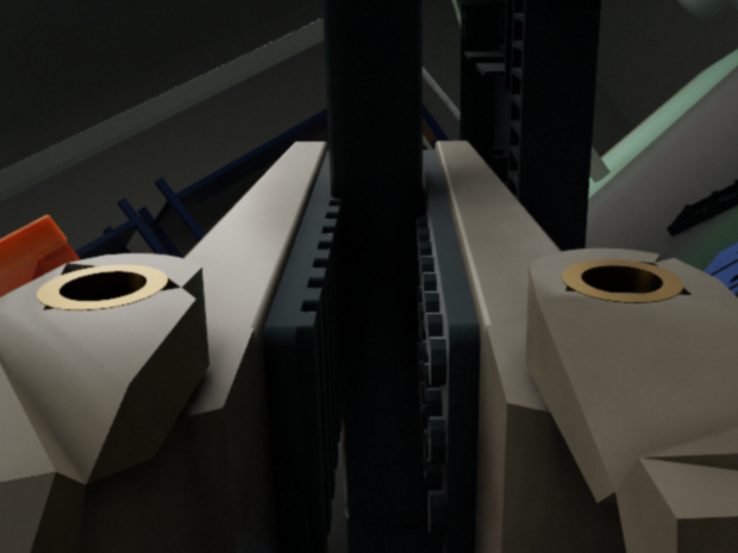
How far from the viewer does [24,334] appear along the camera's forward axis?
0.035 m

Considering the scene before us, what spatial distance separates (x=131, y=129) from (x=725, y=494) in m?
1.777

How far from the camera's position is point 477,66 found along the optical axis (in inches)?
8.36

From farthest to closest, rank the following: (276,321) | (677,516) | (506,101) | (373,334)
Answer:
(506,101)
(373,334)
(276,321)
(677,516)

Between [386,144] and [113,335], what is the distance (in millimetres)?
45

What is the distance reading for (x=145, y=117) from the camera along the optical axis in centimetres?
172.2

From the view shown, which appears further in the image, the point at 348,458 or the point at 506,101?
the point at 506,101

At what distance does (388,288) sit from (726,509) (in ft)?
0.193

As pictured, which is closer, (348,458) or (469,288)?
(469,288)

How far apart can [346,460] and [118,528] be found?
0.050 m

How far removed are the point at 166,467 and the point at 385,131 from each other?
45 mm

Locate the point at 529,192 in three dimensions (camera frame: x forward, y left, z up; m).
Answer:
(0.146, -0.029, 0.016)

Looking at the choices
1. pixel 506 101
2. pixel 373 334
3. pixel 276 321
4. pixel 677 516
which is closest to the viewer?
pixel 677 516

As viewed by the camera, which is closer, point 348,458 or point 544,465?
point 544,465

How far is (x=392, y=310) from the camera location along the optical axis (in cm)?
8.2

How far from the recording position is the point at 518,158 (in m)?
0.146

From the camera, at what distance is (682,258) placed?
1.019 metres

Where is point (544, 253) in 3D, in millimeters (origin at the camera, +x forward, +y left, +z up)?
(59, -13, 2)

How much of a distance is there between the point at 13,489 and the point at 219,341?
0.066 ft

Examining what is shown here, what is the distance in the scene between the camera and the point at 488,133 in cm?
26.4

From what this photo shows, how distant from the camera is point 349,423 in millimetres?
87

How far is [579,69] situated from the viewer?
0.138 meters

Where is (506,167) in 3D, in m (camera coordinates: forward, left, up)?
(0.231, -0.040, 0.032)
